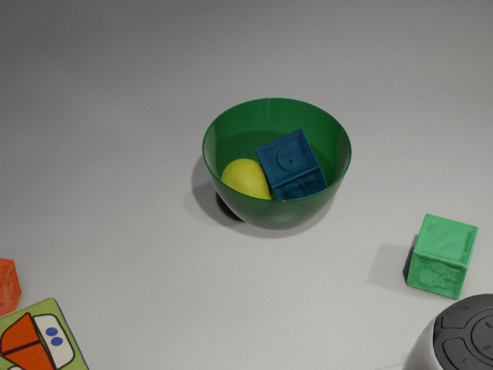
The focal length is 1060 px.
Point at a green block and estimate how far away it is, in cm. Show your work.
Pixel: (448, 239)
Edges: (431, 292), (451, 220)
Size in pixels = sqrt((451 - 431)^2 + (292 - 220)^2) = 75 px
Physical size: about 7.5 cm
Depth = focal length * physical size / size in pixels = 1060 * 7.5 / 75 = 106.0 cm
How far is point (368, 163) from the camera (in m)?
1.191
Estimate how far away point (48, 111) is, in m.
1.241
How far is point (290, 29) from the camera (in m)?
1.350
